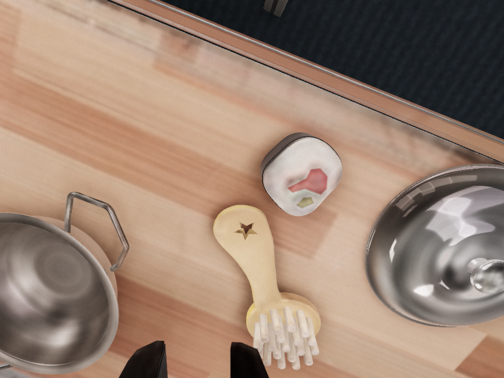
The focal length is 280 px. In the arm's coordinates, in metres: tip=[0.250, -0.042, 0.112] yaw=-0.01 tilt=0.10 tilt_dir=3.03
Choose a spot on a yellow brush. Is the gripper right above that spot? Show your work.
Yellow brush: at (268, 316)
Spot straight below the gripper: (213, 283)
Error right in the picture ≈ 0.031 m
Error up in the picture ≈ -0.010 m
Picture right, in the arm's axes = (cos(yaw), sin(yaw)) = (cos(-0.01), sin(-0.01)) = (1.000, -0.010)
Picture up, in the arm's axes = (-sin(yaw), cos(yaw)) = (0.010, 1.000)
Move = error right * picture right + error up * picture up = 0.031 * (1.000, -0.010) + (-0.010) * (0.010, 1.000) = (0.031, -0.010) m
Goal = tip + move = (0.250, -0.042) + (0.031, -0.010) = (0.281, -0.052) m
Distance to move = sqrt(0.031^2 + (-0.010)^2) = 0.033 m
Lined up (within 0.02 m)? 0.033 >= 0.02, so no
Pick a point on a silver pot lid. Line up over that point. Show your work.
Silver pot lid: at (474, 219)
Spot straight below the gripper: (213, 283)
Error right in the picture ≈ 0.121 m
Error up in the picture ≈ 0.050 m
Picture right, in the arm's axes = (cos(yaw), sin(yaw)) = (cos(-0.01), sin(-0.01)) = (1.000, -0.010)
Picture up, in the arm's axes = (-sin(yaw), cos(yaw)) = (0.010, 1.000)
Move = error right * picture right + error up * picture up = 0.121 * (1.000, -0.010) + 0.050 * (0.010, 1.000) = (0.121, 0.049) m
Goal = tip + move = (0.250, -0.042) + (0.121, 0.049) = (0.371, 0.007) m
Distance to move = sqrt(0.121^2 + 0.049^2) = 0.131 m
Lined up before moving (within 0.02 m)? 0.131 >= 0.02, so no
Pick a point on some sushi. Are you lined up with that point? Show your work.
Sushi: at (309, 158)
Spot straight below the gripper: (213, 283)
Error right in the picture ≈ 0.043 m
Error up in the picture ≈ 0.078 m
Picture right, in the arm's axes = (cos(yaw), sin(yaw)) = (cos(-0.01), sin(-0.01)) = (1.000, -0.010)
Picture up, in the arm's axes = (-sin(yaw), cos(yaw)) = (0.010, 1.000)
Move = error right * picture right + error up * picture up = 0.043 * (1.000, -0.010) + 0.078 * (0.010, 1.000) = (0.044, 0.078) m
Goal = tip + move = (0.250, -0.042) + (0.044, 0.078) = (0.294, 0.036) m
Distance to move = sqrt(0.044^2 + 0.078^2) = 0.090 m
Lined up (within 0.02 m)? 0.090 >= 0.02, so no
